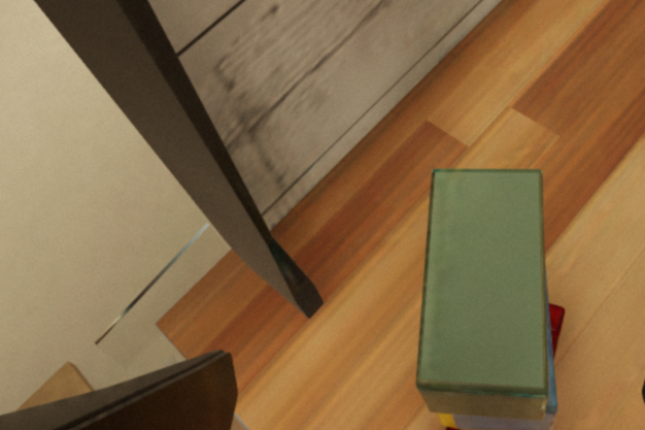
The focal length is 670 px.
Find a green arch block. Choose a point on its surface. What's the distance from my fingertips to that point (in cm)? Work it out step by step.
Where the fingertips would meet: at (441, 369), depth ~ 12.0 cm
Green arch block: at (475, 247), depth ~ 17.3 cm
Forward = object depth - fingertip depth = 17.3 - 12.0 = 5.3 cm
Right of the fingertips ~ 1.3 cm
Down from the fingertips ~ -1.4 cm
Straight-line distance = sqrt(forward**2 + right**2 + down**2) = sqrt(5.3**2 + 1.3**2 + (-1.4)**2) = 5.6 cm
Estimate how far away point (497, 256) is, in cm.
17.1
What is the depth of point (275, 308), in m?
0.297
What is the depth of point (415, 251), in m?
0.301
